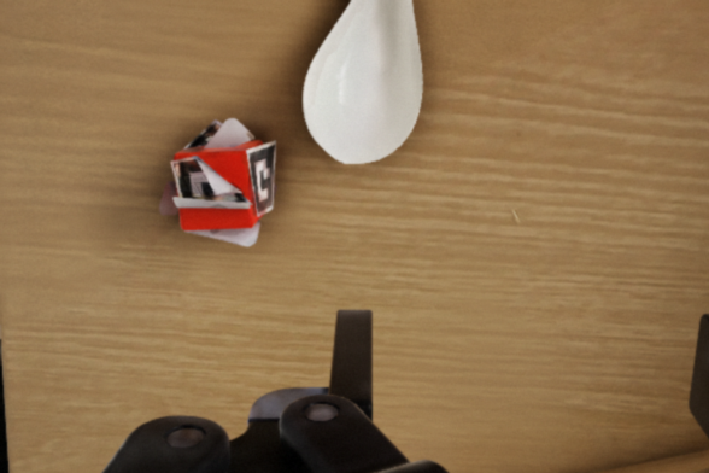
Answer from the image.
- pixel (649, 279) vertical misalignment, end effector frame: 56 millimeters down.
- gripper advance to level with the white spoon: 182 millimeters.
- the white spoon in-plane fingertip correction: 31 millimeters to the left; 26 millimeters up.
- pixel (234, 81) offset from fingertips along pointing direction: 187 millimeters.
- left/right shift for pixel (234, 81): 89 millimeters to the left.
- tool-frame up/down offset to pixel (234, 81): 26 millimeters up.
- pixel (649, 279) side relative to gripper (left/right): Right.
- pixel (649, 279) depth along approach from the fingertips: 177 millimeters.
